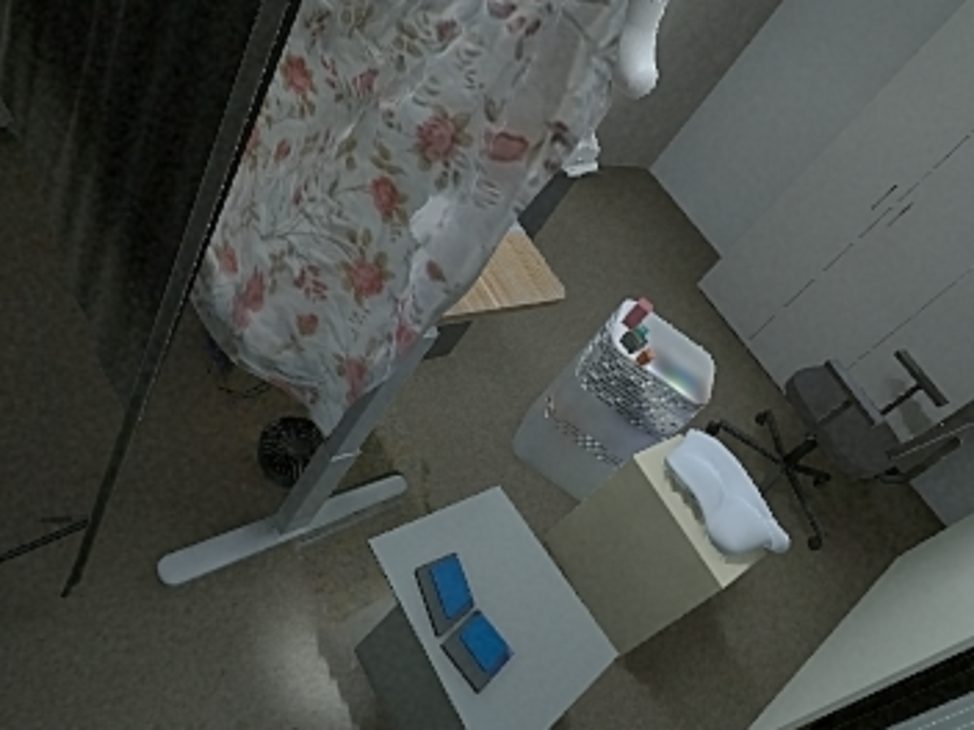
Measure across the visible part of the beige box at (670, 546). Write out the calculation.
Actual span ≈ 40.0 cm
Opposite edges: (619, 467), (705, 600)
Span in pixels = √((705 - 619)² + (600 - 467)²) = 158 px
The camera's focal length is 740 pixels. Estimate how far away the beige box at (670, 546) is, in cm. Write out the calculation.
Depth = focal length × actual span / span in pixels = 740 × 40.0 / 158 = 187.3 cm
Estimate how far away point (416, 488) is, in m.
2.157
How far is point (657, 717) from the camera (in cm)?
207.6
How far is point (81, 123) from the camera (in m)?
1.266
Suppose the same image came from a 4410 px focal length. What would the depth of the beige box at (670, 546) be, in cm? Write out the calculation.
Depth = focal length × actual span / span in pixels = 4410 × 40.0 / 158 = 1116.5 cm
